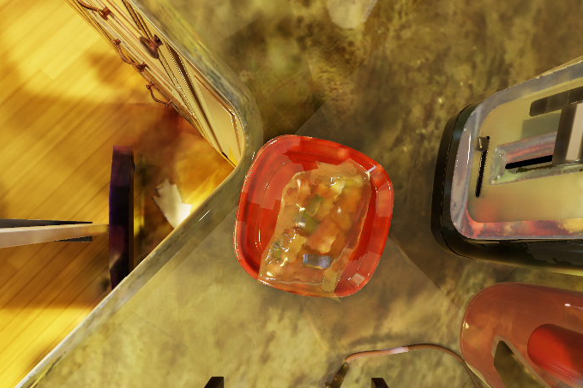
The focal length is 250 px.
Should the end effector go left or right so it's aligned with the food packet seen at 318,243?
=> right
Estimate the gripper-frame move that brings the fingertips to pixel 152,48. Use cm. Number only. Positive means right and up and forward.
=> -20.2, +35.3, +18.1
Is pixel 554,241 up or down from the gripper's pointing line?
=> up
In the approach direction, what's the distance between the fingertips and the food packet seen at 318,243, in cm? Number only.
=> 7.1
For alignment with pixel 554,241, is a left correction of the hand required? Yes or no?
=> No.
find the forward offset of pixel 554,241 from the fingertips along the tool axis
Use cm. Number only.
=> 1.2
